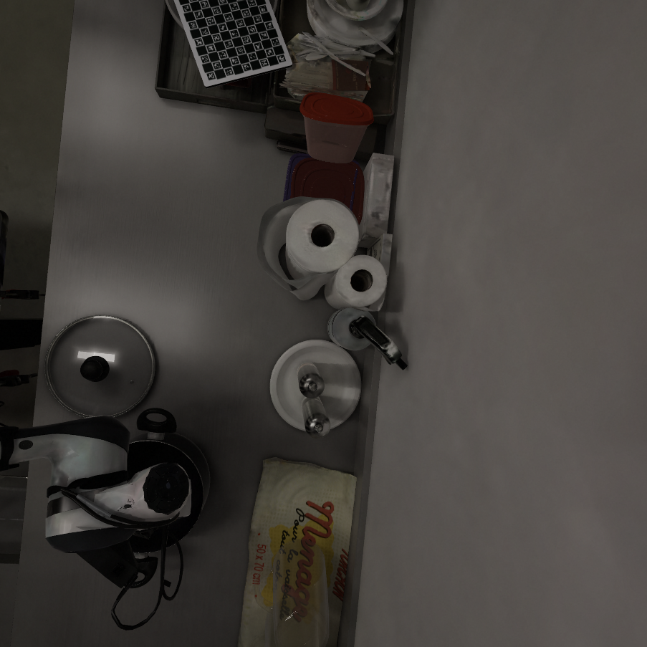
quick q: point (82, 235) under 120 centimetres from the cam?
yes
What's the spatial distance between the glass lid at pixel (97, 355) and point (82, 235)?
Roughly 29.0 centimetres.
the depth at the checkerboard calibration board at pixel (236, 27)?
80.2 centimetres from the camera.
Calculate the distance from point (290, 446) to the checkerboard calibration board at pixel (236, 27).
Best guess: 97.2 centimetres.
